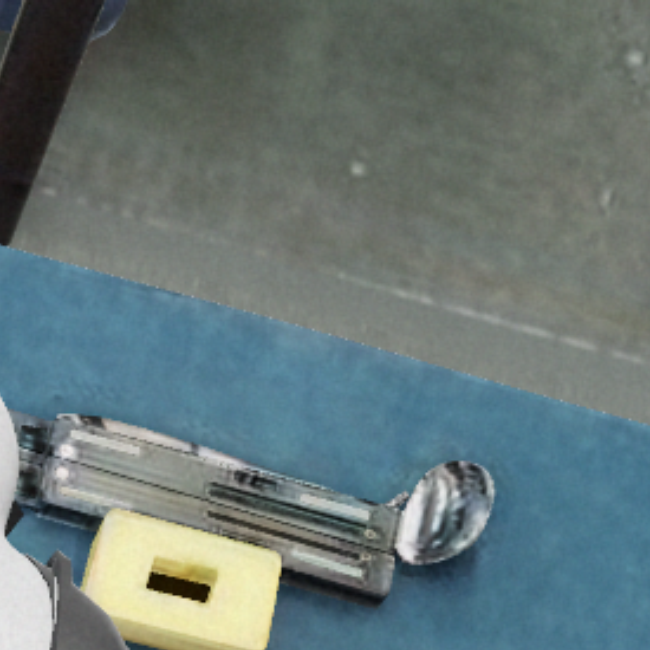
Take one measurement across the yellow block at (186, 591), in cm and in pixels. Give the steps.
Real span ≈ 11.3 cm
Opposite edges: (88, 565), (271, 614)
Span in pixels = √((271 − 88)² + (614 − 565)²) = 189 px
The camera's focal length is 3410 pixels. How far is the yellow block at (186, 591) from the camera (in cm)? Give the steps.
Distance from the camera = focal length × real span ÷ span in pixels = 3410 × 11.3 ÷ 189 = 203.9 cm
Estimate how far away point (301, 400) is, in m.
2.13
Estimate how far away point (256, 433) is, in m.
2.11
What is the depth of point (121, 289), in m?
2.14
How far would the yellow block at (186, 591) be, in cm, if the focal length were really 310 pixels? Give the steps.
Distance from the camera = focal length × real span ÷ span in pixels = 310 × 11.3 ÷ 189 = 18.5 cm
